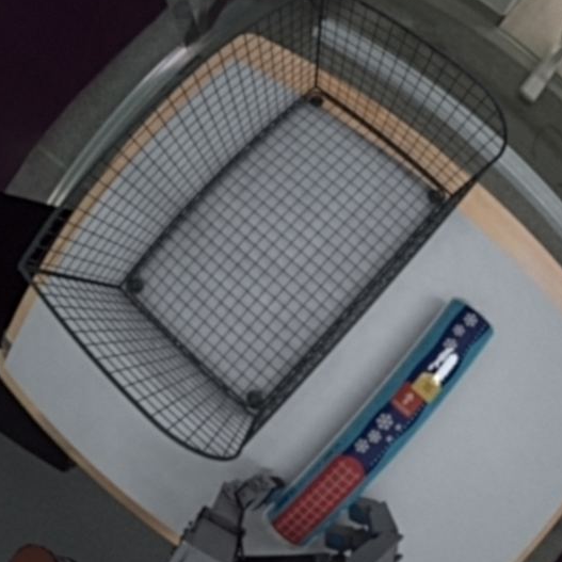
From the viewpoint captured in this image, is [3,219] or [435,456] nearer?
[435,456]

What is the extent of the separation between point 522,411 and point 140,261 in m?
0.46

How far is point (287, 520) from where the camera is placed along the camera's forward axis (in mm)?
281

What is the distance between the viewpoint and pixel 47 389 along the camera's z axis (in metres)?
0.36

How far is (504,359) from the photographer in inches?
13.34

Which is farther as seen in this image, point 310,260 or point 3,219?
point 3,219

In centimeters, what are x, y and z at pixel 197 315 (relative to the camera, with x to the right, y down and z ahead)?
(-8.4, 3.3, 35.5)

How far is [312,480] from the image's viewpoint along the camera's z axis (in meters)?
0.29

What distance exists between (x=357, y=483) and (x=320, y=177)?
30.4 centimetres

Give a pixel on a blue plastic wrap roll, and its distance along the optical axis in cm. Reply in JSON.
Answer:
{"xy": [458, 341], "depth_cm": 29.0}

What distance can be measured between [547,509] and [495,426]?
17.4cm

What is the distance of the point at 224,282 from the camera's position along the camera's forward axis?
1.201 feet

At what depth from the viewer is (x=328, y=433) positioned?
341 mm

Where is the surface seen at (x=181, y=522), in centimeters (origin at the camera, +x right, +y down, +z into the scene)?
(-12.2, 27.2, 33.6)

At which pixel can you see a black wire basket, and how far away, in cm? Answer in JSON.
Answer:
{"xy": [315, 101], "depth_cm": 37.7}

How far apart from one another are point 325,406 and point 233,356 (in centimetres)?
10.8

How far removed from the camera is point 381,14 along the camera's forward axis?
0.22m

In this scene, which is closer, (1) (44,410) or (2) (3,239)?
(1) (44,410)

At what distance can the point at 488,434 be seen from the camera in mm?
329
